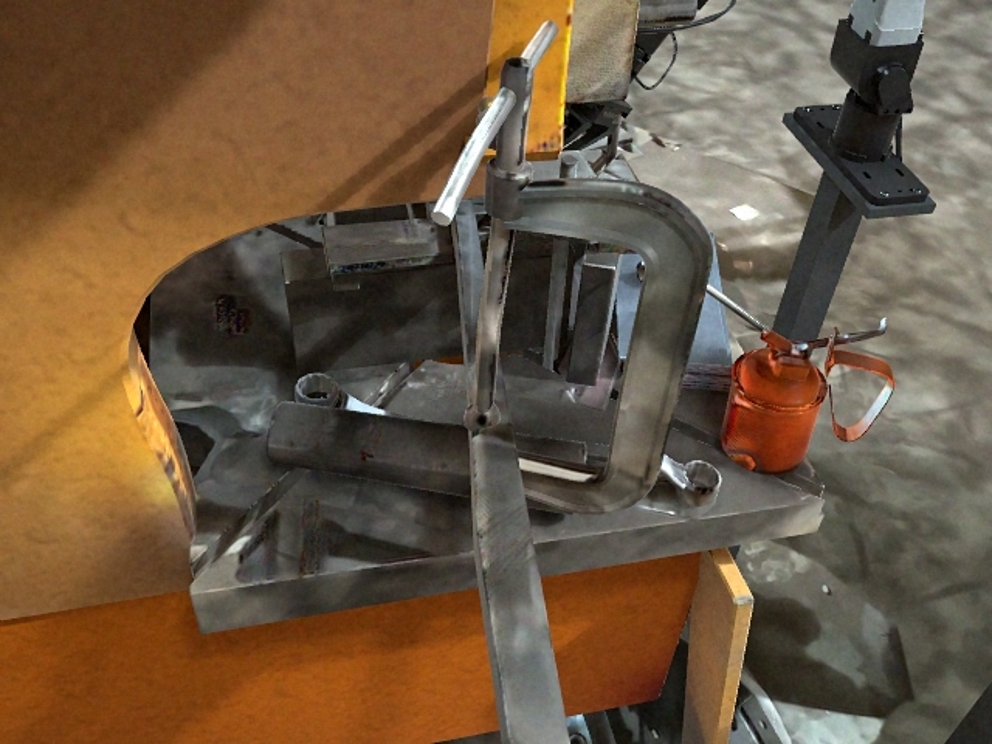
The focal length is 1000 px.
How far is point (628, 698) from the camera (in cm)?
104.2
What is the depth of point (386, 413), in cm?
81.1
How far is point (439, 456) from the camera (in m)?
0.729
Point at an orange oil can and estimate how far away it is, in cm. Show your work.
Pixel: (754, 416)
Edges: (731, 380), (890, 367)
Size in the image = sqrt((890 - 731)^2 + (380 - 367)^2) = 160 px
True size: about 11.7 cm
Distance from the camera = focal length * true size / size in the image = 1000 * 11.7 / 160 = 73.1 cm
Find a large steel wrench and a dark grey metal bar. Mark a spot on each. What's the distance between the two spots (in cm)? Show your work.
Large steel wrench: at (709, 478), depth: about 77.6 cm
Dark grey metal bar: at (372, 448), depth: about 73.5 cm
Difference across the image: about 25.7 cm
Depth difference = 77.6 - 73.5 = 4.1 cm
Distance = sqrt(difference across the image^2 + depth difference^2) = sqrt(25.7^2 + 4.1^2) = 26.0 cm
